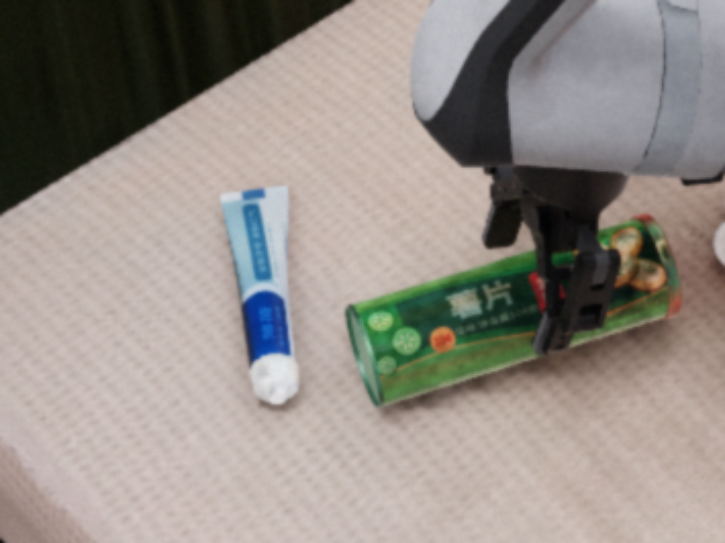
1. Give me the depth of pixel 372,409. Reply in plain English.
Depth: 1.24 metres.
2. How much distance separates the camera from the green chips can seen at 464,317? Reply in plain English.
It's 1.21 metres away.
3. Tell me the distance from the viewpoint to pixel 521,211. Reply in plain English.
Depth: 1.24 metres.
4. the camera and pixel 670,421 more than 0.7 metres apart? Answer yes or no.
yes
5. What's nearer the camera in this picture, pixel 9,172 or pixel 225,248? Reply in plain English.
Going with pixel 225,248.
